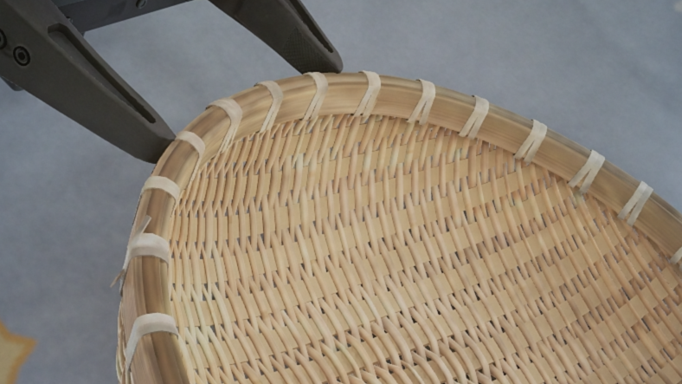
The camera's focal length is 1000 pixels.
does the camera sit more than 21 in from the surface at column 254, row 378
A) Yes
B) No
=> B
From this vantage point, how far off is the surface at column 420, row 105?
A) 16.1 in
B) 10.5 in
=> A
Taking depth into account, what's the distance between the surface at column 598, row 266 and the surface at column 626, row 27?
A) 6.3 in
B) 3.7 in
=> A
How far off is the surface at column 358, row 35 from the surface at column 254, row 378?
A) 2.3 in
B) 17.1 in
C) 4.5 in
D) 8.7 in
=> D
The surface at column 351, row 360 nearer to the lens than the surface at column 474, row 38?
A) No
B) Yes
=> B
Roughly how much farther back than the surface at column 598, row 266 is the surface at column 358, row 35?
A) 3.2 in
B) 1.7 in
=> A
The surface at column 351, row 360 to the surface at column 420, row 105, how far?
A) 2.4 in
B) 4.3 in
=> B
